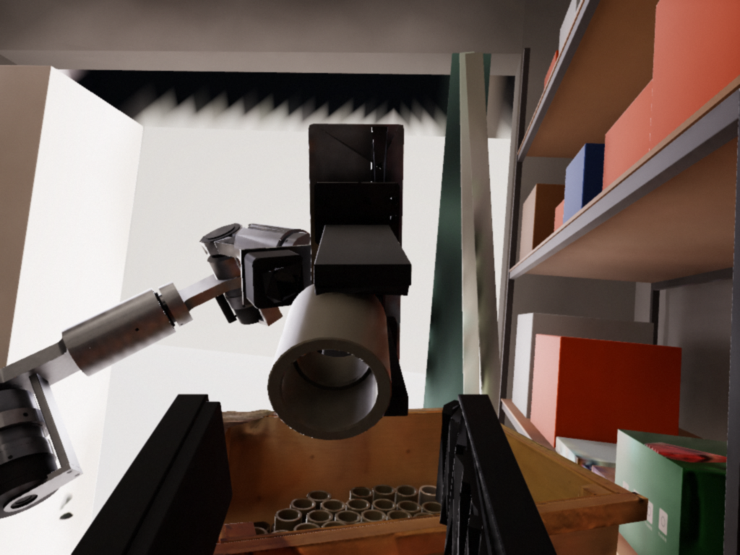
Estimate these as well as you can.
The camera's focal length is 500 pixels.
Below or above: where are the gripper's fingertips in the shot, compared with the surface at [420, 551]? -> above
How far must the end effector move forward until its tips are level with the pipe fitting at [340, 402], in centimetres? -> 3.1 centimetres
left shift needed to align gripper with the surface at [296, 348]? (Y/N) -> Y
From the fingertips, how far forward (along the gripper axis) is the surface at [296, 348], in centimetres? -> 1.8 centimetres
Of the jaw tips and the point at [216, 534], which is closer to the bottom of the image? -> the point at [216, 534]
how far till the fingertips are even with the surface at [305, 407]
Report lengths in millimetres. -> 25 millimetres
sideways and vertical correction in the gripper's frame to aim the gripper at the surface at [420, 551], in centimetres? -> 4.9 centimetres to the right, 27.1 centimetres down
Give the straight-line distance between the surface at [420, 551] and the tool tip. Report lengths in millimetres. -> 339 millimetres
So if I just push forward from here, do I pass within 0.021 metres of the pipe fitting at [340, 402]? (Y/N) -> Y
